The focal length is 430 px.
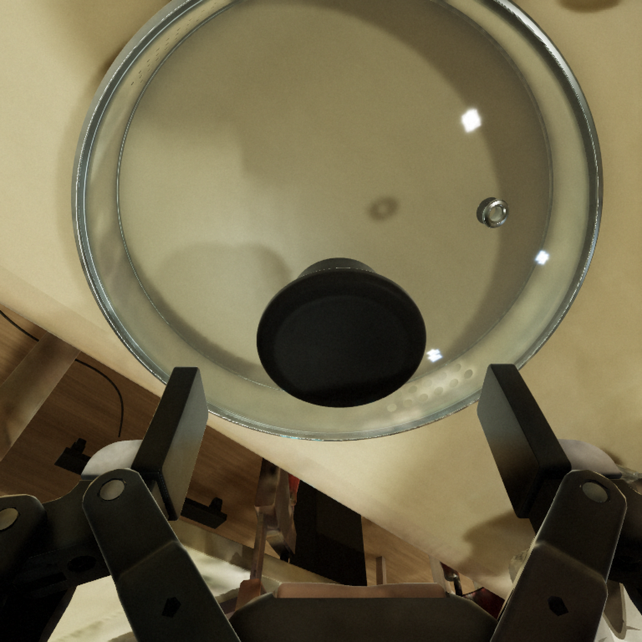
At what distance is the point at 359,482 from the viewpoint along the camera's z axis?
31.1cm

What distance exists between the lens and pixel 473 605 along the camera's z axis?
74 millimetres

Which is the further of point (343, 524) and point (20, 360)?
point (20, 360)

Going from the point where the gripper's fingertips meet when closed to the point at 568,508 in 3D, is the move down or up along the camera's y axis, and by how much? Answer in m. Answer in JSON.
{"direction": "down", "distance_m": 0.023}

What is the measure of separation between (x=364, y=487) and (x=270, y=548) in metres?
1.802

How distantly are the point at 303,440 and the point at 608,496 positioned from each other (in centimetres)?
21.3

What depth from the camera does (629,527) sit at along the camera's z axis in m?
0.087

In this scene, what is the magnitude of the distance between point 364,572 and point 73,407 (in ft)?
3.766

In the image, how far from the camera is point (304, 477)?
30.8 centimetres

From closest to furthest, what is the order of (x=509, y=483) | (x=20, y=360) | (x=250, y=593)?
1. (x=509, y=483)
2. (x=250, y=593)
3. (x=20, y=360)

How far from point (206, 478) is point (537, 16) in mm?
1662

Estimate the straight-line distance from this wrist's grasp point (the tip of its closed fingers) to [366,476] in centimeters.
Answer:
19.1

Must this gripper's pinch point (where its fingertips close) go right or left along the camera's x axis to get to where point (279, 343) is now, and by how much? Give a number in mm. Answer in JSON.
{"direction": "left", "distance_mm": 20}

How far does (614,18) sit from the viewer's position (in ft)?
0.502

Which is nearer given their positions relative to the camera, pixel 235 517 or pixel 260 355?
pixel 260 355

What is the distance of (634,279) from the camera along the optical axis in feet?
0.703

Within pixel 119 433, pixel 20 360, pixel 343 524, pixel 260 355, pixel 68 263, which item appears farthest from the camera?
pixel 119 433

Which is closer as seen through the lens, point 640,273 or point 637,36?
point 637,36

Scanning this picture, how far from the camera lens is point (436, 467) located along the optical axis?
0.301 meters

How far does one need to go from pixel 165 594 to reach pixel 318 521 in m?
0.573

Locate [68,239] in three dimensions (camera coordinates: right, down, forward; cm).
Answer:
(-11.8, -3.8, 20.1)

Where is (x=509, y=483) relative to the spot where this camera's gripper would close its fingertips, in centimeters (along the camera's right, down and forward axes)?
(4.2, 2.9, -3.1)

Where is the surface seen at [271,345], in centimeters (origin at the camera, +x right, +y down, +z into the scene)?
(-1.5, 0.8, 13.4)

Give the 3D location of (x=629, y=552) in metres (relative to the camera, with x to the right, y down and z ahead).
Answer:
(0.062, 0.047, 0.087)

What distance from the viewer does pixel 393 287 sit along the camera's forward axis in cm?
12.4

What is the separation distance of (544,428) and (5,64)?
0.218 m

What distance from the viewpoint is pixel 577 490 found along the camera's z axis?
89 mm
